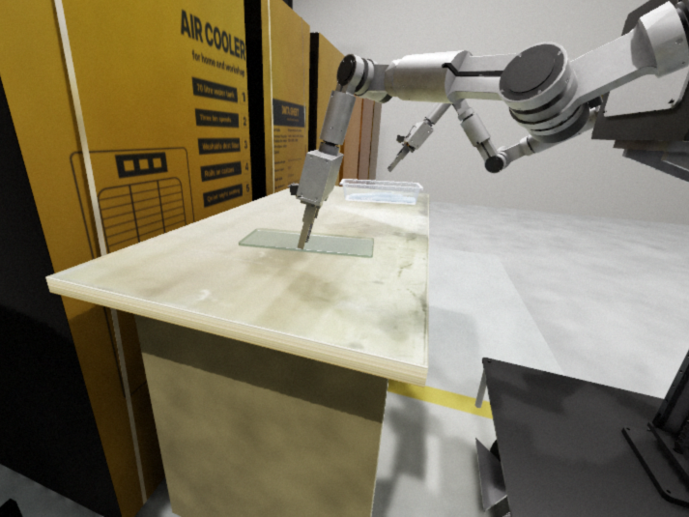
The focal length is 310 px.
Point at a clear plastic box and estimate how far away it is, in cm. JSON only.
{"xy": [390, 190], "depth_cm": 108.9}
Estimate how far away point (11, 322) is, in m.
0.667
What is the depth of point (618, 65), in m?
0.300
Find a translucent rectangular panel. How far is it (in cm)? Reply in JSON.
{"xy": [345, 247], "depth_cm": 65.7}
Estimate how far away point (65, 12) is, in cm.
52.8
